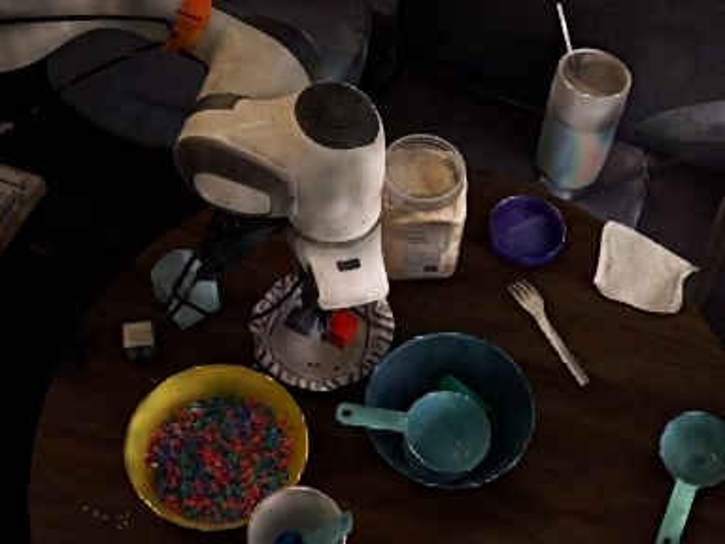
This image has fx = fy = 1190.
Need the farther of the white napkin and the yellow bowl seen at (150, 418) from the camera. the white napkin
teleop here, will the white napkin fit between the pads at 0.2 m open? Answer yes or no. yes
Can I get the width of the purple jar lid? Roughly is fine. 0.1 m
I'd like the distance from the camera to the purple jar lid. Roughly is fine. 1.4 m
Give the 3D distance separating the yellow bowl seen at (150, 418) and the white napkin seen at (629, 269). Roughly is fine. 0.6 m
